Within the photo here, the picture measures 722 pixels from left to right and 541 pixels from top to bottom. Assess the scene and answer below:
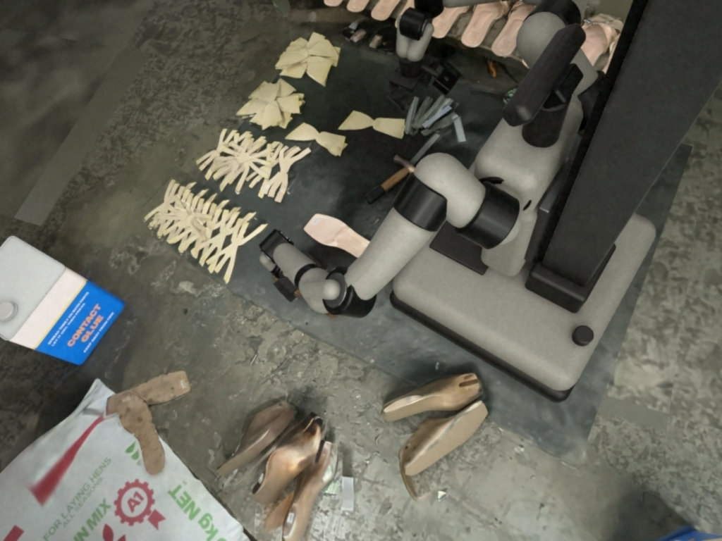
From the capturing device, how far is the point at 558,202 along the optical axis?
0.890 meters

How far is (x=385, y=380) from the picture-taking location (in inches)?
52.42

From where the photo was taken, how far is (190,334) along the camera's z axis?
1.471 metres

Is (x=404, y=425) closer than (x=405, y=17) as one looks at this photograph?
No

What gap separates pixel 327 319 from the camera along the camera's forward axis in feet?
4.665

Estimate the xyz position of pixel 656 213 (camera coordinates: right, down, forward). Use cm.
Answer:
(80.4, -15.4, 139.3)

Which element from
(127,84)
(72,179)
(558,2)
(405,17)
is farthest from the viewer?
(127,84)

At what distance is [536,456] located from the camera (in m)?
1.206

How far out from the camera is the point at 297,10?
193.7 cm

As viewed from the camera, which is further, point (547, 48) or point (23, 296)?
point (23, 296)

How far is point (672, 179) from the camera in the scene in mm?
1425

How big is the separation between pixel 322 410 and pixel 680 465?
2.756ft

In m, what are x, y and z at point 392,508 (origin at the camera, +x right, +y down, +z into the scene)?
(0.074, 0.563, 1.209)

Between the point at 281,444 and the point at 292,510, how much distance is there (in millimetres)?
152

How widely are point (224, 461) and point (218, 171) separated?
0.898 meters

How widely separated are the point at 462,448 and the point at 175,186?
1201 millimetres

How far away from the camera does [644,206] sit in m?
1.407
